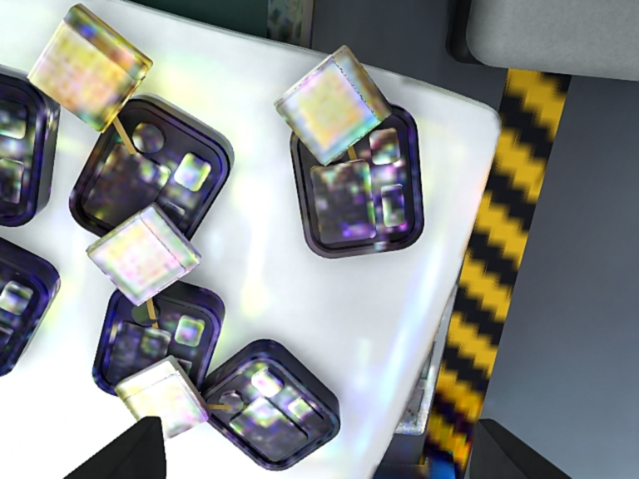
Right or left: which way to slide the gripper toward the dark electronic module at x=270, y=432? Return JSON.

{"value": "left"}

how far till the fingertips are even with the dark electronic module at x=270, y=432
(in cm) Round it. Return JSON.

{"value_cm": 9}

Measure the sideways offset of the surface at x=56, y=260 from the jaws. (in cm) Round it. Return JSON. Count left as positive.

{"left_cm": 9}

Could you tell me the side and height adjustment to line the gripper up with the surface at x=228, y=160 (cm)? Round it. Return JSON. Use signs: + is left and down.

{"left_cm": 3, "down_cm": -3}

